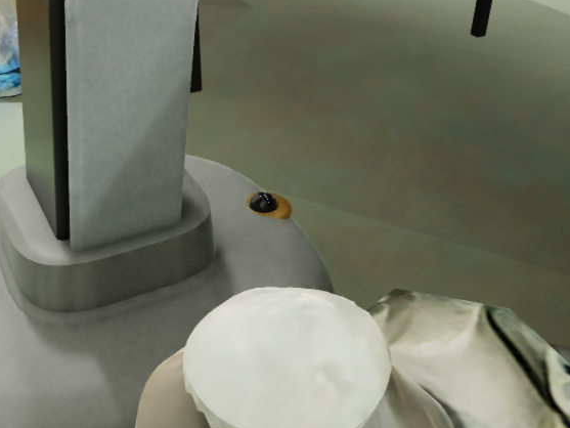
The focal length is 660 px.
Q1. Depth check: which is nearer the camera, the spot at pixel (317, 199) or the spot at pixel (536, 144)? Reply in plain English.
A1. Looks like the spot at pixel (317, 199).

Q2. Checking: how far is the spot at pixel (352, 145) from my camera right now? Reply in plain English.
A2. Roughly 162 cm from the viewpoint.

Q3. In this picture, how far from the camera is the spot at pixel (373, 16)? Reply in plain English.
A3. Depth: 246 cm.

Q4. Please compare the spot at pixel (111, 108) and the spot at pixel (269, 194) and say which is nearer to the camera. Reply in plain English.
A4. Looks like the spot at pixel (111, 108).

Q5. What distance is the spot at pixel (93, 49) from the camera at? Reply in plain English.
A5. The camera is 60 cm from the spot at pixel (93, 49).

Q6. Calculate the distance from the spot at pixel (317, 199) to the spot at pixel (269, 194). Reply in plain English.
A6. Around 51 cm, point to point.

